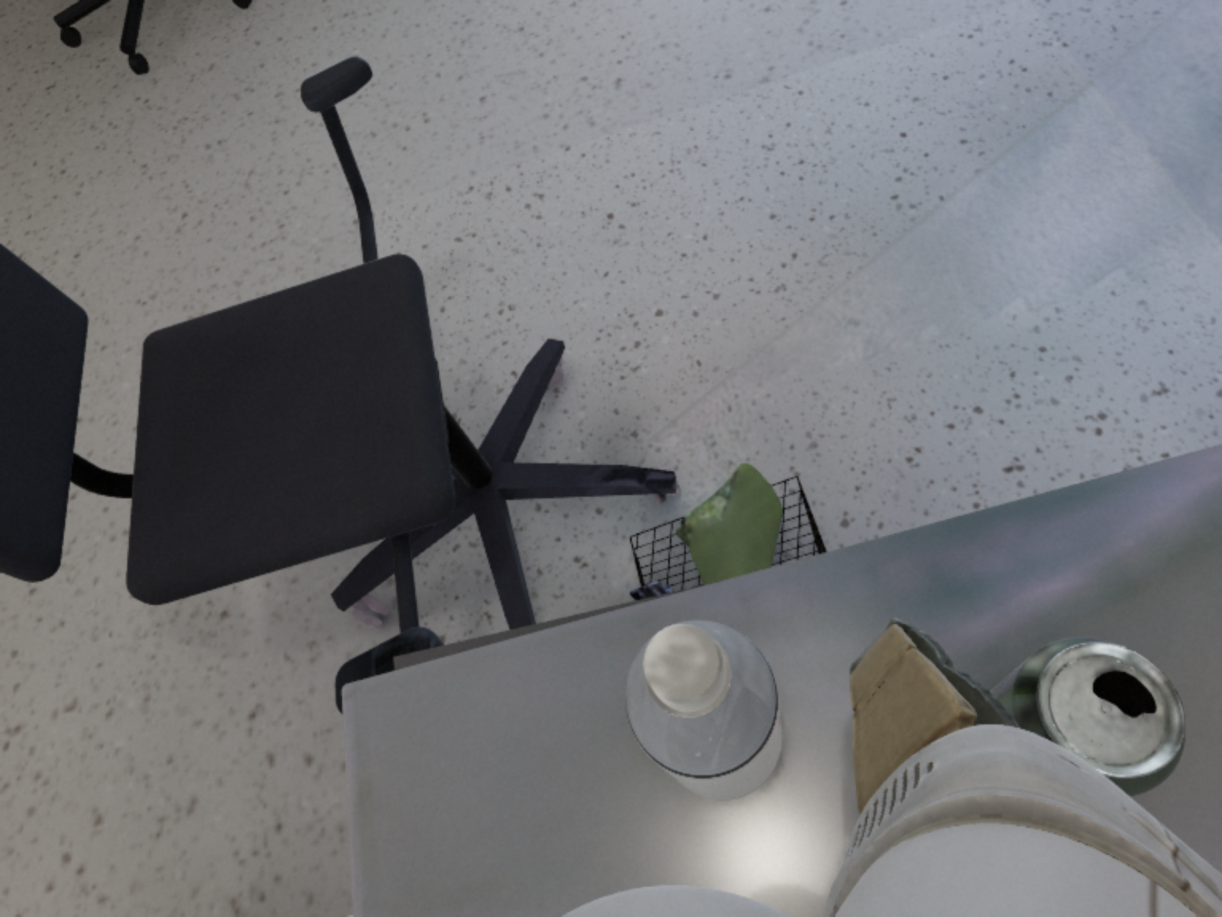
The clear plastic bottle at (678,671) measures 0.04 m across.
